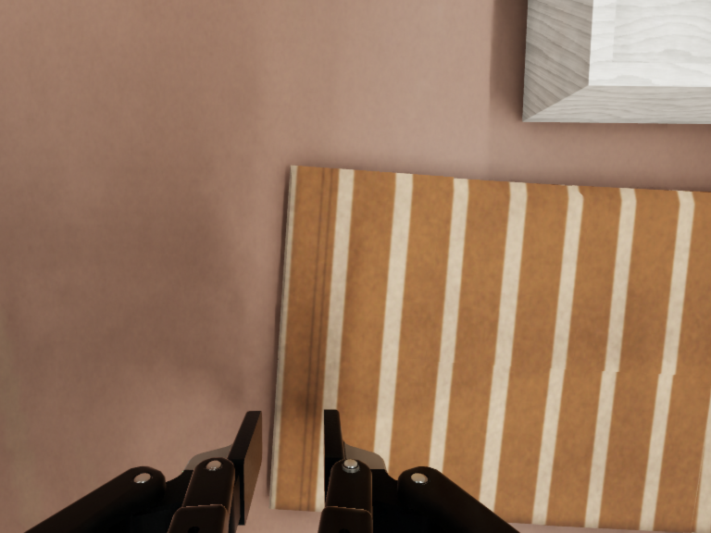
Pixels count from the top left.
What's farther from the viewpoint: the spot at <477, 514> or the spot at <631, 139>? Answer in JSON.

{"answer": "spot at <631, 139>"}

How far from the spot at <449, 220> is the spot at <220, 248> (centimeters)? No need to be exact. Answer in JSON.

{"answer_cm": 11}

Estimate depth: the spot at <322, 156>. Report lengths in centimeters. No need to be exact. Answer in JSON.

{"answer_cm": 18}

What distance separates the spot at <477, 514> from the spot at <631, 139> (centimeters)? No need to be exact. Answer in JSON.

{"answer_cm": 18}

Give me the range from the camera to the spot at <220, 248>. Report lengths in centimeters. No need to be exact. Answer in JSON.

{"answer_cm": 18}

